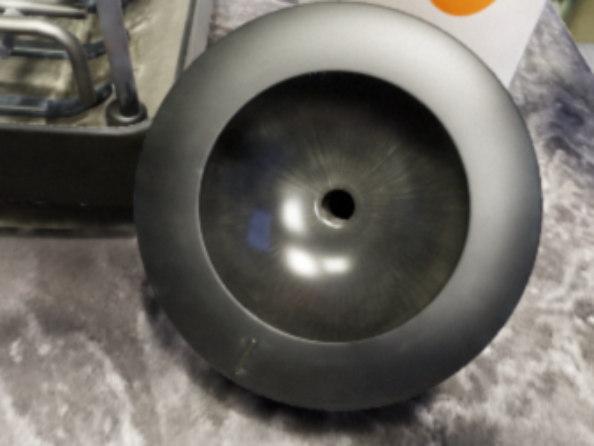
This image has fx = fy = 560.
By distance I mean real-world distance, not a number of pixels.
| point (x=311, y=234) → point (x=413, y=313) length | 3.3 centimeters. |
| Euclidean distance point (x=268, y=374) to point (x=543, y=408) | 8.0 centimeters. |
| d(point (x=338, y=271), point (x=180, y=445)) | 5.7 centimeters. |
| lens-to-point (x=268, y=374) distance | 12.6 centimeters. |
| point (x=417, y=78) vs point (x=311, y=234) farther | Point (x=311, y=234). |
